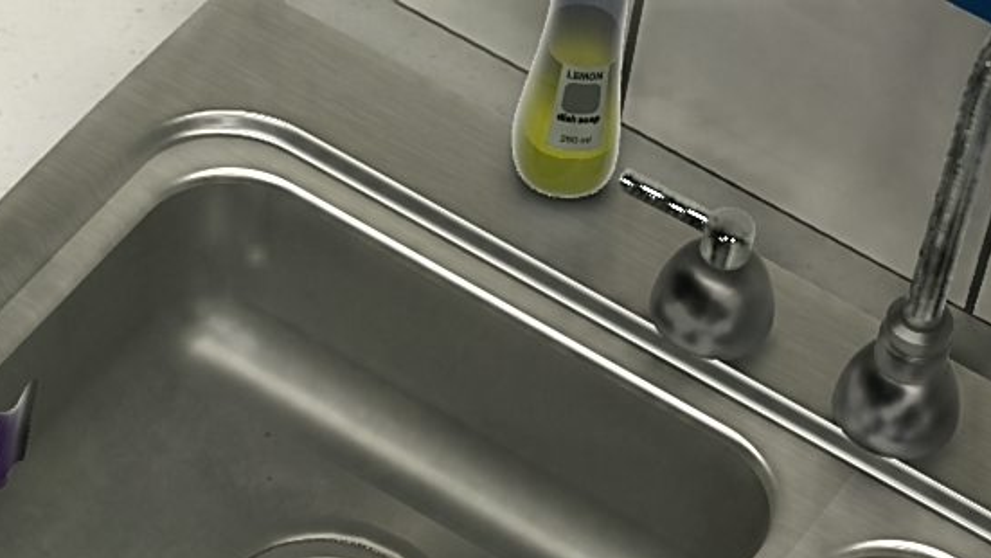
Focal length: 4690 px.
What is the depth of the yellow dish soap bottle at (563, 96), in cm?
236.9
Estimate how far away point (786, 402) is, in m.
2.24
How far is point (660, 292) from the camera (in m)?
2.25
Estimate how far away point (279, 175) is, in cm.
232.4
